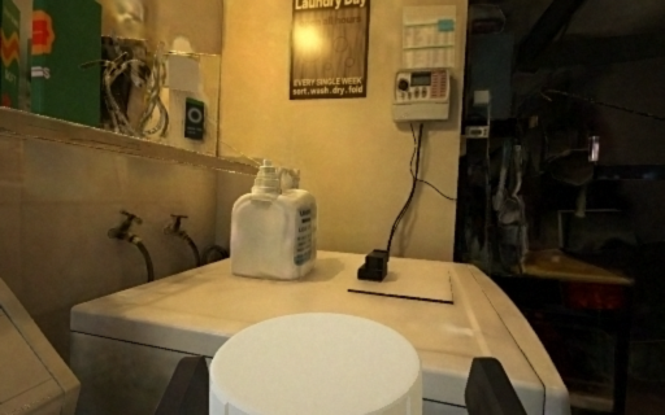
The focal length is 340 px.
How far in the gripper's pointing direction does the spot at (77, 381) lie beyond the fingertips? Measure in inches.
6.4 inches

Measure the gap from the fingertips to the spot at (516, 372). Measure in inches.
14.0 inches

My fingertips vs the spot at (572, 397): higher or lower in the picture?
Higher

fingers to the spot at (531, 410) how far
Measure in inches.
13.9 inches

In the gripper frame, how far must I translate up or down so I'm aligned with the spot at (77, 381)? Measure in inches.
Down 9.6 inches

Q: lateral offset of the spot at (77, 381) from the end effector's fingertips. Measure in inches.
Left 11.1 inches

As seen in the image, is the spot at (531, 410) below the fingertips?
Yes

